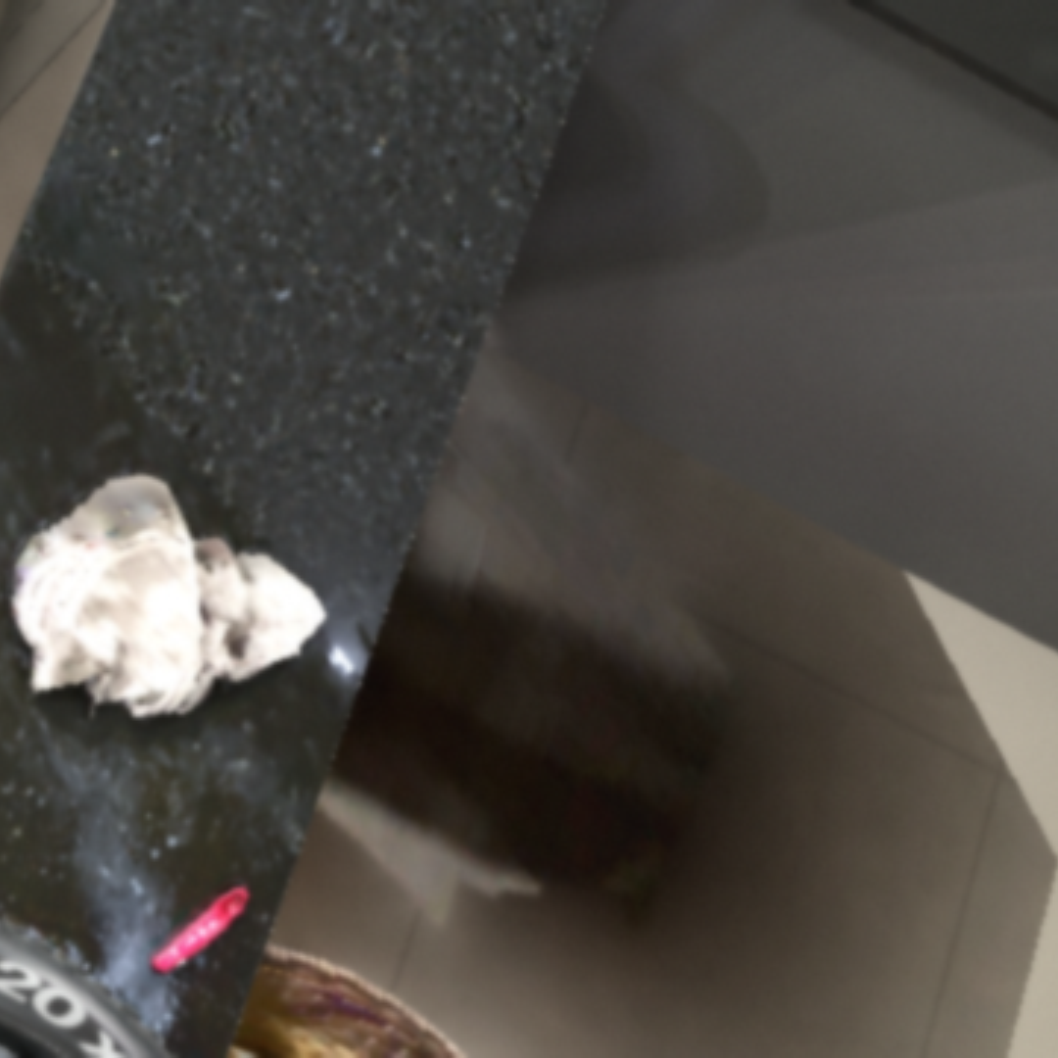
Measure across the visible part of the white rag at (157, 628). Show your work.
Actual size: about 19.6 cm
Edge pixels: (29, 539), (231, 680)
Size in the image = sqrt((231 - 29)^2 + (680 - 539)^2) = 246 px
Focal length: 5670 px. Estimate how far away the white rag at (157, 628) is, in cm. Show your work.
Depth = focal length * actual size / size in the image = 5670 * 19.6 / 246 = 451.8 cm
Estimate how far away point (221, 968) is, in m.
4.47
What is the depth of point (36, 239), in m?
4.63
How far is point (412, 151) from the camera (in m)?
4.82
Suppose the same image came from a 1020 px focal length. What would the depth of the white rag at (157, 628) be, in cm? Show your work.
Depth = focal length * actual size / size in the image = 1020 * 19.6 / 246 = 81.3 cm
